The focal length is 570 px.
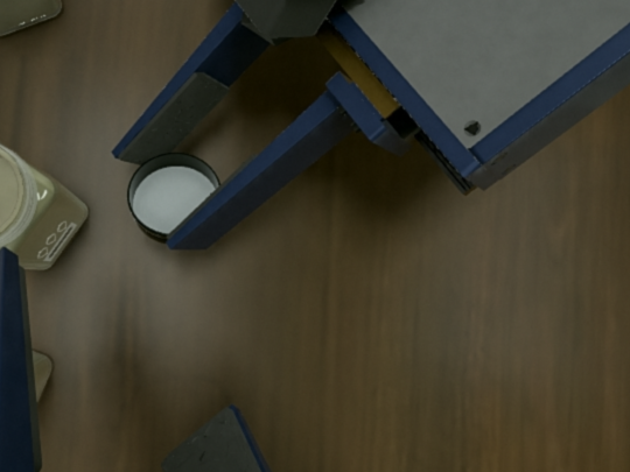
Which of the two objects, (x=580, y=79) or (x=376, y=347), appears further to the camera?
(x=376, y=347)

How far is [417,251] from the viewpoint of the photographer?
12.64 inches

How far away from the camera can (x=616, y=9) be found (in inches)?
6.23

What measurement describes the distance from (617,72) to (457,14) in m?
0.05

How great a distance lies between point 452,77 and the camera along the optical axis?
0.568ft

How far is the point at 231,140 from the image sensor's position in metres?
0.30

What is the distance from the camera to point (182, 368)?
285 mm

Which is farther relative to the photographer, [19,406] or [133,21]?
[133,21]

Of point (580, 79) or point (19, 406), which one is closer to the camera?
point (19, 406)

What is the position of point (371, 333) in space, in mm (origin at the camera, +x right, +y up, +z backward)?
(28, -52, -311)

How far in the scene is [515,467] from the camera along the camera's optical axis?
0.33m

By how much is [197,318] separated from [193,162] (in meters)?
0.08

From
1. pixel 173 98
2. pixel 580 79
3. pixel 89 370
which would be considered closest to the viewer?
pixel 580 79

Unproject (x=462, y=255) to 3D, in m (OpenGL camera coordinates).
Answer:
(0.078, -0.011, -0.328)

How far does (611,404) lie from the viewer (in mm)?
344

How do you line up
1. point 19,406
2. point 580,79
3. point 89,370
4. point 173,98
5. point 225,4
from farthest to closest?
point 225,4 → point 89,370 → point 173,98 → point 580,79 → point 19,406

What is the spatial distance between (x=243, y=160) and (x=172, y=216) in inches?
2.58

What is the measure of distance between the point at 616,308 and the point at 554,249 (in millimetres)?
49

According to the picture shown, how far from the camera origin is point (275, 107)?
30.7 centimetres

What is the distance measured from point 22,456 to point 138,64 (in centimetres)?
25.8

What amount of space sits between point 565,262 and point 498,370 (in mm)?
72

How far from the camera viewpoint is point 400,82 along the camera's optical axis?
17.9 centimetres

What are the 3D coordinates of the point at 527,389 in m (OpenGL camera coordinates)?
(0.114, -0.084, -0.332)
